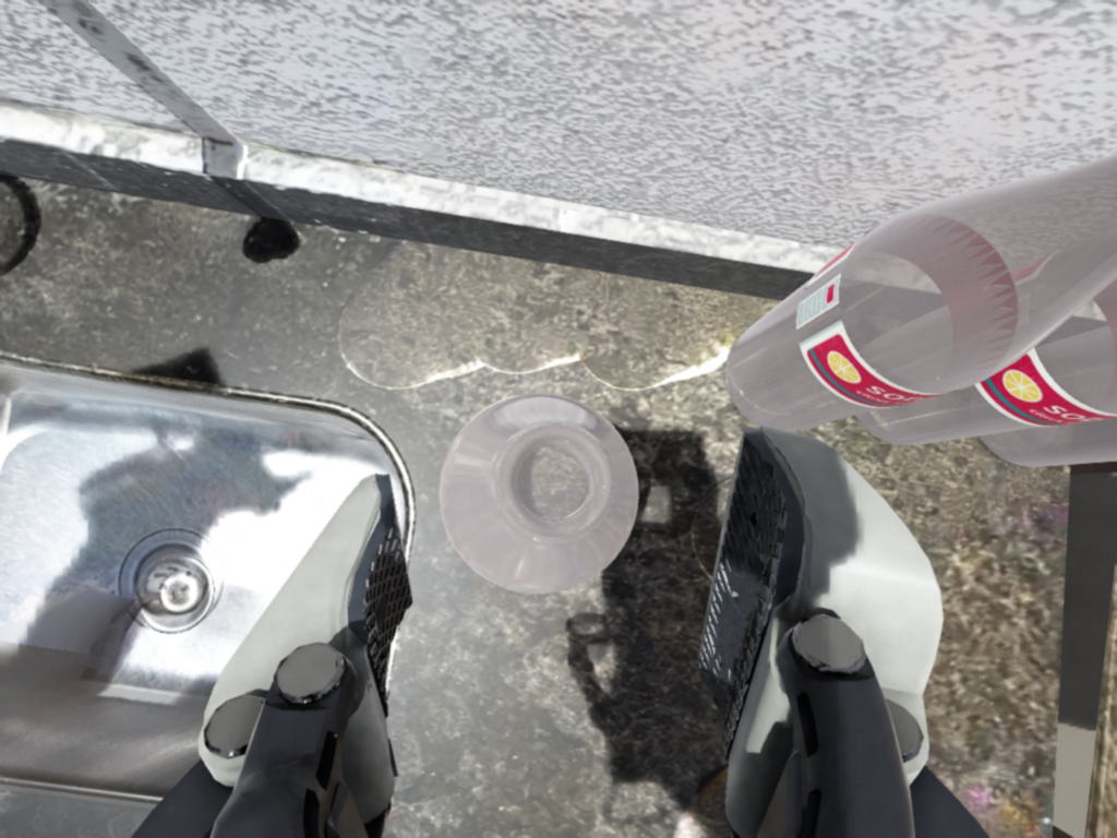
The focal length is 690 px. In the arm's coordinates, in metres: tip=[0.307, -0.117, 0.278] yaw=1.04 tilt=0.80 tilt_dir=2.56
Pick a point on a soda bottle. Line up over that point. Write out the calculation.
Soda bottle: pixel (571, 505)
Going straight down, the gripper lands at: (532, 498)
Offset right in the image ≈ 0.026 m
Offset up in the image ≈ -0.005 m
Image right, in the arm's axes = (cos(yaw), sin(yaw)) = (cos(1.04), sin(1.04)) = (0.506, 0.862)
Image up, in the arm's axes = (-sin(yaw), cos(yaw)) = (-0.862, 0.506)
Move = offset right * image right + offset up * image up = 0.026 * (0.506, 0.862) + (-0.005) * (-0.862, 0.506) = (0.017, 0.020) m
Target = tip + move = (0.307, -0.117) + (0.017, 0.020) = (0.324, -0.097) m
Distance to move = sqrt(0.017^2 + 0.020^2) = 0.026 m
Lined up before the move (within 0.02 m)? 0.026 >= 0.02, so no
